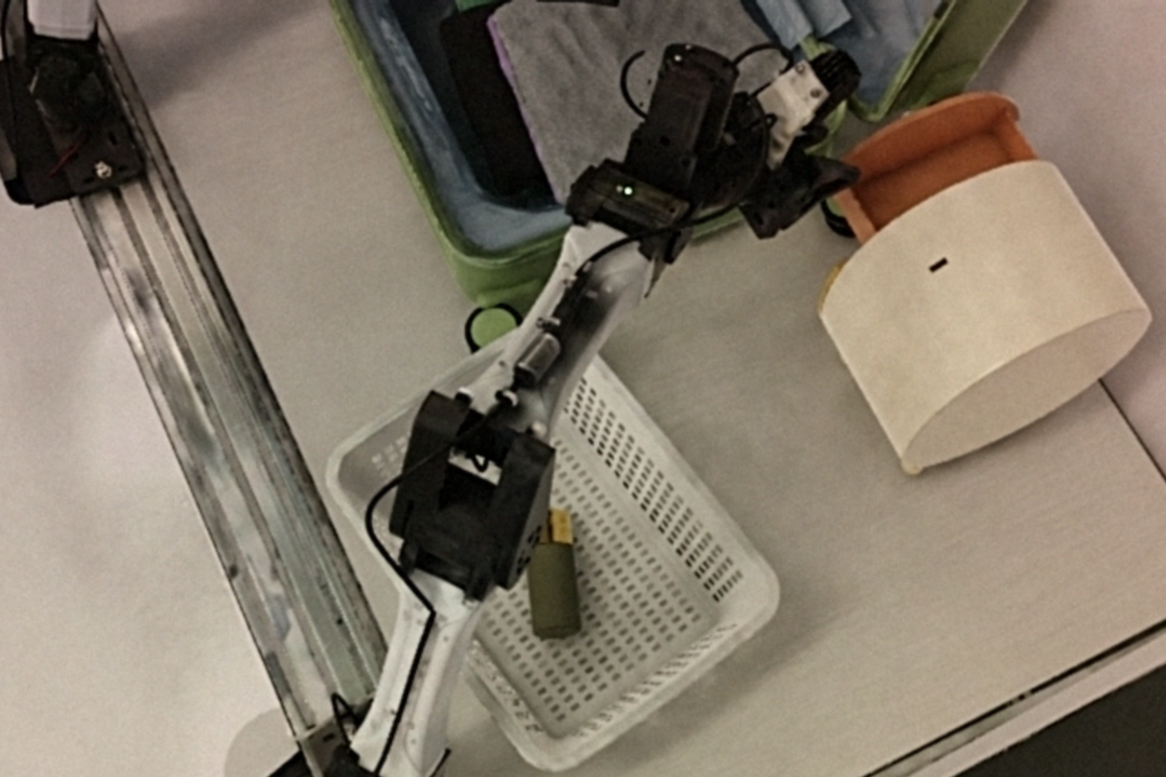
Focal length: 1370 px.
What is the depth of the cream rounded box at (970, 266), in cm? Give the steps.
True span ≈ 23.5 cm
Endpoints: (839, 352), (1076, 198)
Apparent span = √((1076 − 839)² + (352 − 198)²) = 283 px
Distance from the camera = focal length × true span ÷ apparent span = 1370 × 23.5 ÷ 283 = 113.8 cm
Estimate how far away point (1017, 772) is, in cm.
200.4
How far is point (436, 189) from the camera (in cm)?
126.9
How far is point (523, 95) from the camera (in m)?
1.308
